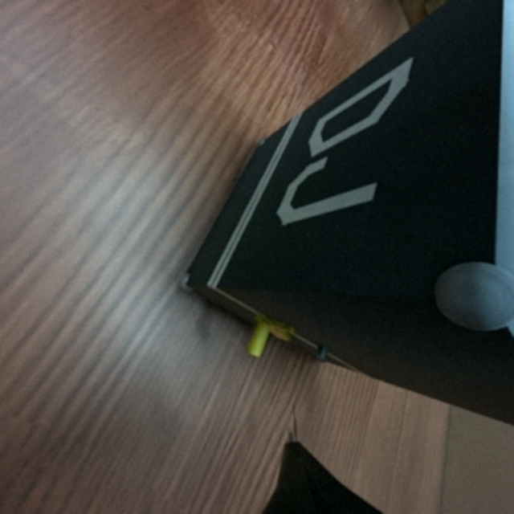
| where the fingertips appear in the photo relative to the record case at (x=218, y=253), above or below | below |
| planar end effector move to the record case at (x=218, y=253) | left: 1.4in, up: 3.1in |
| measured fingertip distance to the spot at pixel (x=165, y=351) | 3.9in |
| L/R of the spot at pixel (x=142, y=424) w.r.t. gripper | left |
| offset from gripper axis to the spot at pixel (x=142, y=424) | left: 3.3in, down: 0.9in |
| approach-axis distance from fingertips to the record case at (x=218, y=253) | 1.9in |
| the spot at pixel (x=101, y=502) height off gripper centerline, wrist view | down: 2.2in |
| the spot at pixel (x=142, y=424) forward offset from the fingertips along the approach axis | 2.2in |
